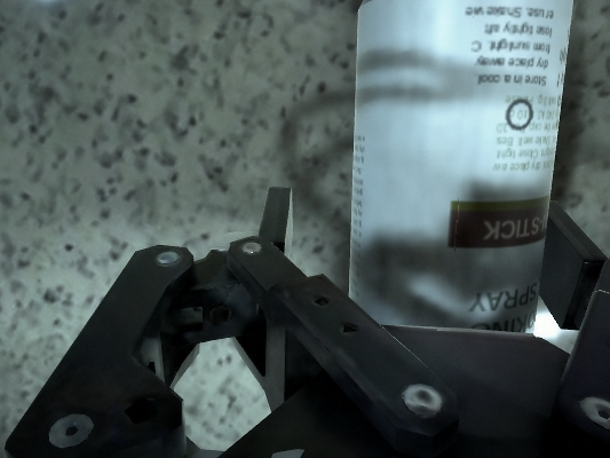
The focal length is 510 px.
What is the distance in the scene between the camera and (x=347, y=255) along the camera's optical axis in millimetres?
179

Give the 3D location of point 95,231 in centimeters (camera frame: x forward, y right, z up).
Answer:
(18.0, -7.4, -0.1)

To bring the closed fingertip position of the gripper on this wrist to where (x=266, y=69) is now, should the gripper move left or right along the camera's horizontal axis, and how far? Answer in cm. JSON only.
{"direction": "left", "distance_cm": 4.5}

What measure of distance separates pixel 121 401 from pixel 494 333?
0.07 meters

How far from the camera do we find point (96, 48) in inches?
6.54

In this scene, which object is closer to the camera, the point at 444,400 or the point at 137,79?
the point at 444,400

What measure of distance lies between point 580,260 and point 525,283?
0.01 meters

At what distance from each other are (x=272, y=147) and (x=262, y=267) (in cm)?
7.1

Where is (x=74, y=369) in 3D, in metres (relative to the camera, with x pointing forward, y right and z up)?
(0.082, -0.037, -0.023)

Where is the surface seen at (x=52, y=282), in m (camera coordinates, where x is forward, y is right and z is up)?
(0.184, -0.092, -0.019)

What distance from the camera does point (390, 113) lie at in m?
0.12

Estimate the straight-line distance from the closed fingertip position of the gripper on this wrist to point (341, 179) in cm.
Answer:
2.3

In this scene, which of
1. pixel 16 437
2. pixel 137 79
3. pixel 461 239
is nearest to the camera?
pixel 16 437

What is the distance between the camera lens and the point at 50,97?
17.0cm

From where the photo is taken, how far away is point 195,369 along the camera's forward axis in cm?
19.1

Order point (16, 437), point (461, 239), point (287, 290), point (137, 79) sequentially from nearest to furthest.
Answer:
point (16, 437)
point (287, 290)
point (461, 239)
point (137, 79)

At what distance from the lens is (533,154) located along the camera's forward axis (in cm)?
12.2

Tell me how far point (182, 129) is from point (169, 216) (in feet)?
0.10

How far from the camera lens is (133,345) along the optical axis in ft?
0.29

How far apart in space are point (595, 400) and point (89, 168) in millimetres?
160

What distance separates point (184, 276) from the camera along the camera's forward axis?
11.0 centimetres

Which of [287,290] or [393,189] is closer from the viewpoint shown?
[287,290]

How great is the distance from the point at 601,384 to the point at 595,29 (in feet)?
0.42

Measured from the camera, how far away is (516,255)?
0.13 m

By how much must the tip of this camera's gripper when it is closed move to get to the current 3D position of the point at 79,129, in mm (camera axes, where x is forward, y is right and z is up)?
(1, -109, 27)

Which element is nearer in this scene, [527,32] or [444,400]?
[444,400]

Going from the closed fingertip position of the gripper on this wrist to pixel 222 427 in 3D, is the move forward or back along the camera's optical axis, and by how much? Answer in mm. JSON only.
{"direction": "forward", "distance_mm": 25}
